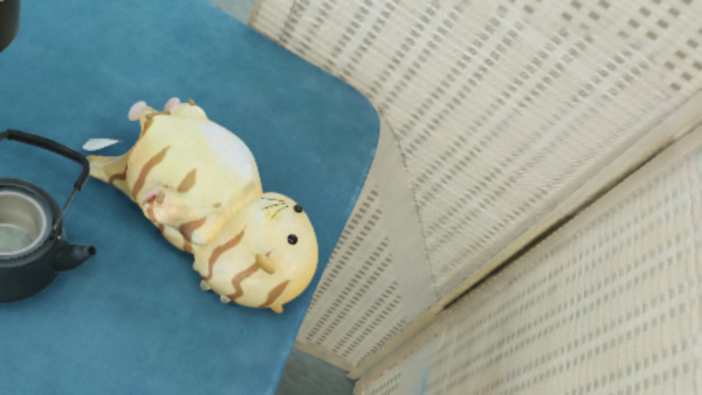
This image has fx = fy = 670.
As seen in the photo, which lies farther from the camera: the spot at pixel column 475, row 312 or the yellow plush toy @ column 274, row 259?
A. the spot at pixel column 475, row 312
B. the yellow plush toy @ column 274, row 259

A

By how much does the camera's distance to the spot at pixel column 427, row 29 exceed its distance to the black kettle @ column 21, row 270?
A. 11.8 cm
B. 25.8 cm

B

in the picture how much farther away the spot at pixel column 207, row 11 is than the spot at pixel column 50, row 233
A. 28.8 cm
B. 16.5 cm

A

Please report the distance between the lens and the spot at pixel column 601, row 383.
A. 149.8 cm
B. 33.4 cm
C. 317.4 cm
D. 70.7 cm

D

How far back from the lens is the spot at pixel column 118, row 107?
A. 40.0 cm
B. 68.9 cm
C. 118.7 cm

B

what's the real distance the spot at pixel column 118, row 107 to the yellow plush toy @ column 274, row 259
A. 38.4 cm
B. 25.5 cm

B

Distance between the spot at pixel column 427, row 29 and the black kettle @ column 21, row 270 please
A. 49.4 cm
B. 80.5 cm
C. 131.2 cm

A

